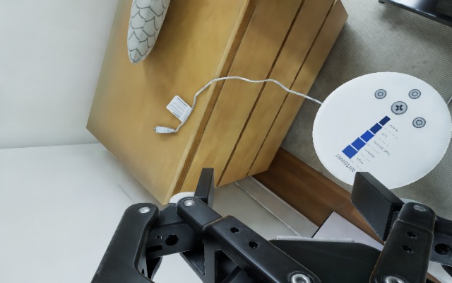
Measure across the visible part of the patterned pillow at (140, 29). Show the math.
Physical span ≈ 7.3 cm
Edges: (128, 28), (158, 32)
Span in pixels = sqrt((158 - 128)^2 + (32 - 28)^2) = 30 px
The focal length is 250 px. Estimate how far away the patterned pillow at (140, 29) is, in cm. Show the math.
Distance from the camera = focal length * physical span / span in pixels = 250 * 7.3 / 30 = 60.8 cm
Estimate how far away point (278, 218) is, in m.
1.165
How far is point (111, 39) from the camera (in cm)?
86.0
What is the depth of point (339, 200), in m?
1.179
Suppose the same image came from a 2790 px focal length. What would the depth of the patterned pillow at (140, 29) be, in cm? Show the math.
Distance from the camera = focal length * physical span / span in pixels = 2790 * 7.3 / 30 = 678.9 cm
